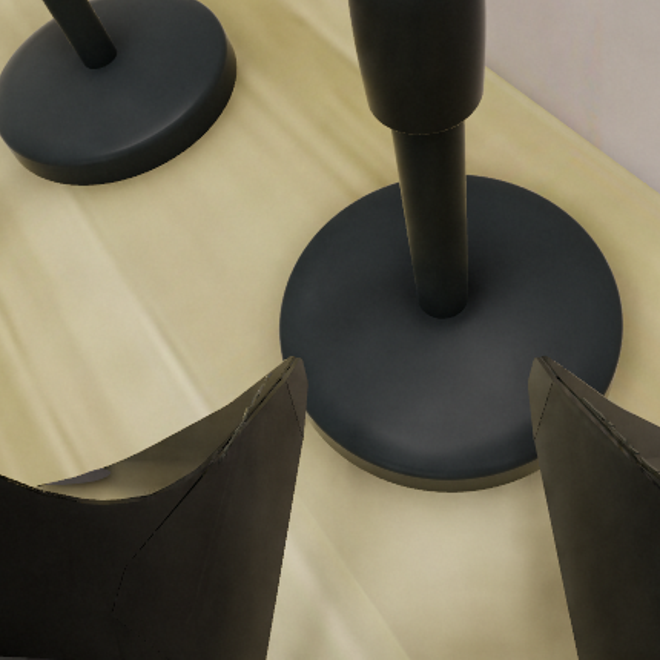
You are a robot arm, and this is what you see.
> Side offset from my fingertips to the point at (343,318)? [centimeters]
2.0 centimeters to the left
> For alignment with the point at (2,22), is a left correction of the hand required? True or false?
true
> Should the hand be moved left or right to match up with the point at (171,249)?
left
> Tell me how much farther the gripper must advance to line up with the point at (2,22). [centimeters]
25.1 centimeters
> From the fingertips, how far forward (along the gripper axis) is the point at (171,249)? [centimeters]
9.6 centimeters
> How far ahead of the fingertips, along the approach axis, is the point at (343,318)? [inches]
1.9 inches
